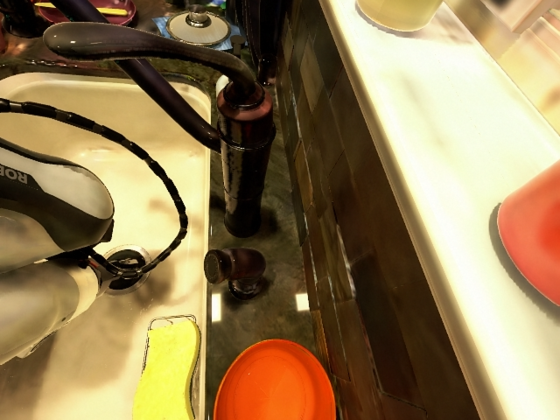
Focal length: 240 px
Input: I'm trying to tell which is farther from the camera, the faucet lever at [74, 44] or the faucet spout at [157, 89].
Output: the faucet spout
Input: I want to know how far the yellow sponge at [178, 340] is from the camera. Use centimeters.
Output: about 33.7 centimeters
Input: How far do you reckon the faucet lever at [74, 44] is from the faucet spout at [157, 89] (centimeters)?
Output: about 13.1 centimeters
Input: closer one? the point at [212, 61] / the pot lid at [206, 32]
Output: the point at [212, 61]
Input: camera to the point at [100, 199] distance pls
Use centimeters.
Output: about 25.8 centimeters
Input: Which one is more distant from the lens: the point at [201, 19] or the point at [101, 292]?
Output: the point at [201, 19]
